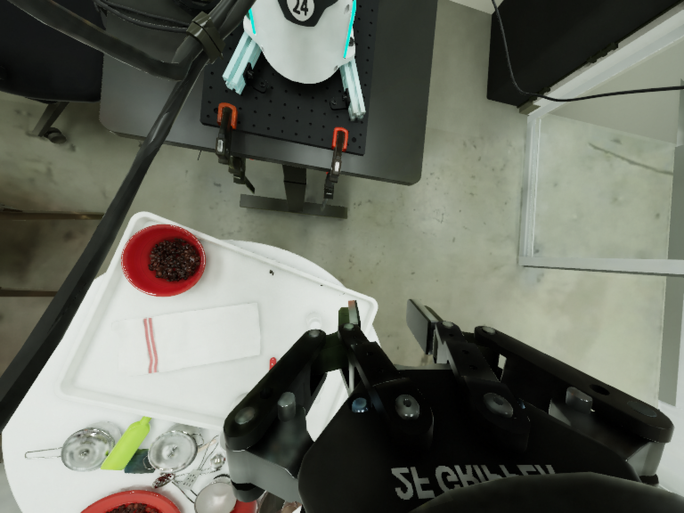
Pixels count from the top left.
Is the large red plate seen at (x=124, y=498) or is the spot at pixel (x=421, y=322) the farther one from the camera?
the large red plate seen at (x=124, y=498)
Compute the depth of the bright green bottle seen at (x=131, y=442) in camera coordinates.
roughly 48.8 cm
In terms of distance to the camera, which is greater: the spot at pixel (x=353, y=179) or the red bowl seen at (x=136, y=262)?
the spot at pixel (x=353, y=179)
